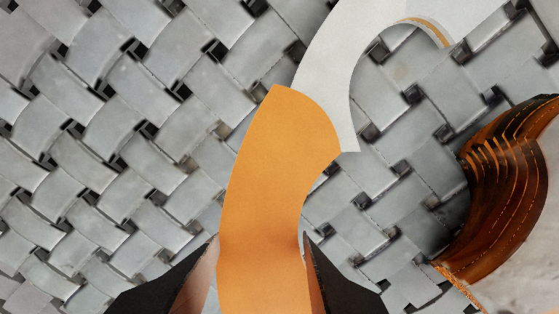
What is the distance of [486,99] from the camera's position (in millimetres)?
136

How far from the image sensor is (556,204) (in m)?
0.10

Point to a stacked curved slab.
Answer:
[491, 220]

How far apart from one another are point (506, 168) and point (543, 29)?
84 millimetres

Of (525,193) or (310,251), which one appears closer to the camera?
(310,251)

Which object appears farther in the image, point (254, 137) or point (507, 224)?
point (507, 224)

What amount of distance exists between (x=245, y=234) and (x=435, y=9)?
139 mm

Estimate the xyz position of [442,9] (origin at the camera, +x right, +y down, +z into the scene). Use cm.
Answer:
(8.2, -7.4, 10.7)

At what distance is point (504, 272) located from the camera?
0.11m

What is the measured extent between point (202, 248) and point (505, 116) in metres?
0.15

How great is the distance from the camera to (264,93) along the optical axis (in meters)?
0.14

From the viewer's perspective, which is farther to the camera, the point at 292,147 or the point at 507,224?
the point at 507,224

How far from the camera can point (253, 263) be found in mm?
77

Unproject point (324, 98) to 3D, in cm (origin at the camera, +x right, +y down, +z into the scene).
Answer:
(2.5, -3.2, 11.8)

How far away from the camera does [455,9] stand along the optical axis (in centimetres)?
10.7

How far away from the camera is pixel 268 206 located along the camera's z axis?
0.07 metres

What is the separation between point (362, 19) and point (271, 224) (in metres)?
0.11

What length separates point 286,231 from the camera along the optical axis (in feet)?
0.24
